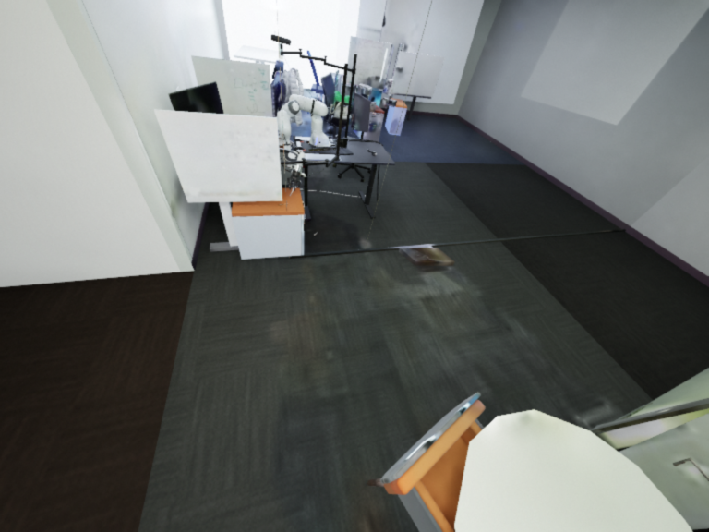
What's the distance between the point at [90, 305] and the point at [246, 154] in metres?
1.64 m
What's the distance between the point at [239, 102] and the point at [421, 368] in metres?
3.19 m
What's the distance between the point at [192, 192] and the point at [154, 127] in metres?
0.45 m
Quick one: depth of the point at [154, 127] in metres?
1.74 m
